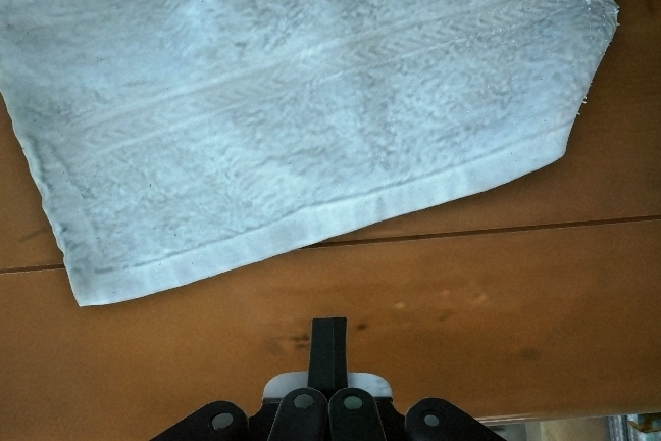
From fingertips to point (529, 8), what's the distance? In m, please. 0.152
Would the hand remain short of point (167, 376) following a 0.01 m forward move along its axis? Yes.
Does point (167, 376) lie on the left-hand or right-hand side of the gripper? left
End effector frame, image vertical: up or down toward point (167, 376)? down
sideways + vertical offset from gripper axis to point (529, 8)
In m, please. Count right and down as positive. 0.080, -0.114
